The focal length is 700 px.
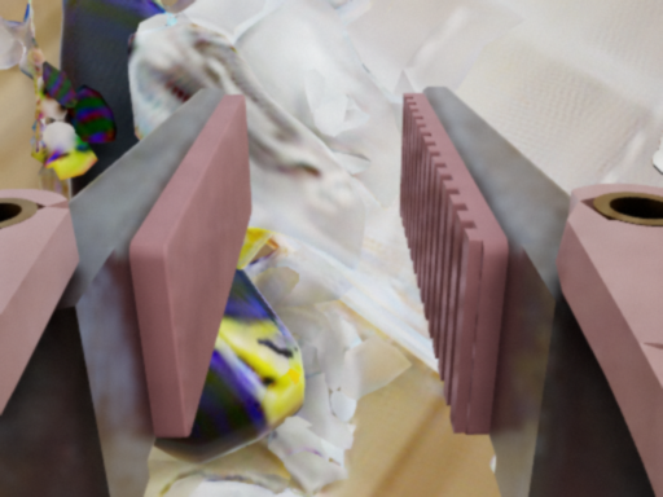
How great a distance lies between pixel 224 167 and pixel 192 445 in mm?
69

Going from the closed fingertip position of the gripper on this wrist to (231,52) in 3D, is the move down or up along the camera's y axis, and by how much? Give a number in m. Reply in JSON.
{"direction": "up", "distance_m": 0.026}

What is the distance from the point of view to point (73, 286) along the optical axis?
0.151 feet

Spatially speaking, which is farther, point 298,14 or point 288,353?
point 298,14

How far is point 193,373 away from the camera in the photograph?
65mm

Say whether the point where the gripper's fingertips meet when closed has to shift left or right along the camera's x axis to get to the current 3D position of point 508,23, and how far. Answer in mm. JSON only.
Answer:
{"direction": "right", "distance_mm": 45}

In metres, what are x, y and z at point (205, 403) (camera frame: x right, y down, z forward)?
(-0.024, 0.029, 0.132)

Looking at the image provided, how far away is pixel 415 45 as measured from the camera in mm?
164

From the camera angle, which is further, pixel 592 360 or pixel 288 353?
pixel 288 353

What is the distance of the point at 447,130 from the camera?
8.5cm

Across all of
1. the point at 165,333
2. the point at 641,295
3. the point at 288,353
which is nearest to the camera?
the point at 641,295

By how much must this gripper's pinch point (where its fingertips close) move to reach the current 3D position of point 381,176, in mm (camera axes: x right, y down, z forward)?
(12, -2, 51)

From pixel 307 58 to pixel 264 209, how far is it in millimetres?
46

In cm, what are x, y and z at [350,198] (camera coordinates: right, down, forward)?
(0.4, -1.0, 13.6)

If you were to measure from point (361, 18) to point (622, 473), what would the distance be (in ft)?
0.438

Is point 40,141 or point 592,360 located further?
point 40,141

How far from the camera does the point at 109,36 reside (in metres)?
0.169

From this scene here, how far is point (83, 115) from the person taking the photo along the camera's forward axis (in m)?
0.151

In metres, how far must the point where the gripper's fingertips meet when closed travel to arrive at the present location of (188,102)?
0.023

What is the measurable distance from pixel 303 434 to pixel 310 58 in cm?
8.3

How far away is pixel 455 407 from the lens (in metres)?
0.063

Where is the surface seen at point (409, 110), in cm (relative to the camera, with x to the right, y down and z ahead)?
(1.1, -1.9, 9.7)

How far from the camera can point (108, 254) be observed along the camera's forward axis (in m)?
0.051

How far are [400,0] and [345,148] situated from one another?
0.137 feet

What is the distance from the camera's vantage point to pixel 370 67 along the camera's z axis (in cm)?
16.1

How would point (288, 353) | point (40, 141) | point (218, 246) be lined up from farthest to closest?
point (40, 141), point (288, 353), point (218, 246)
